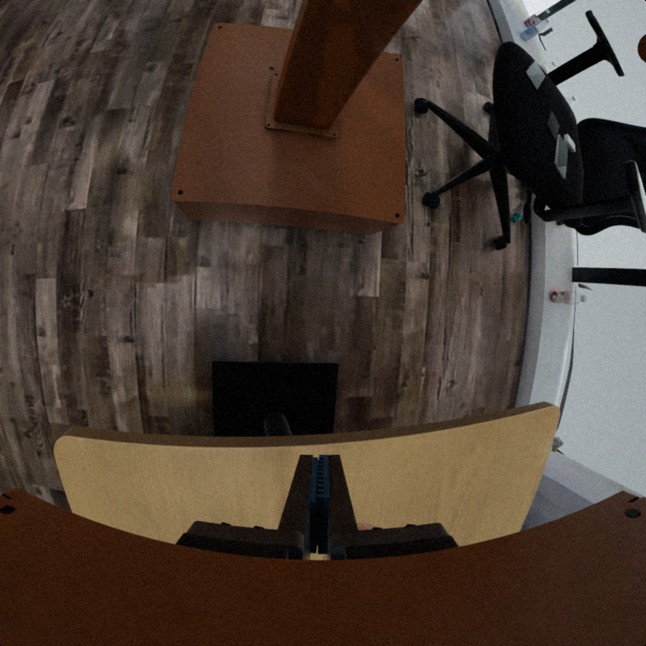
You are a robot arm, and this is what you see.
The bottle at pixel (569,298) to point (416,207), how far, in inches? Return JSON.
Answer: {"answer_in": 30.7}
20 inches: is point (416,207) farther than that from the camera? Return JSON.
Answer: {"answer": true}
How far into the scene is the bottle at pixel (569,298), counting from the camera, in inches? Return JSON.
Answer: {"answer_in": 41.3}
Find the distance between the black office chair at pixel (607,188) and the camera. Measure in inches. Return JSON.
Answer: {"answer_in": 26.8}
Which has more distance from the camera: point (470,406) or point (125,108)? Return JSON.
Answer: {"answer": "point (470,406)"}
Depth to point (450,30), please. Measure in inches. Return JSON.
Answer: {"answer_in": 39.2}
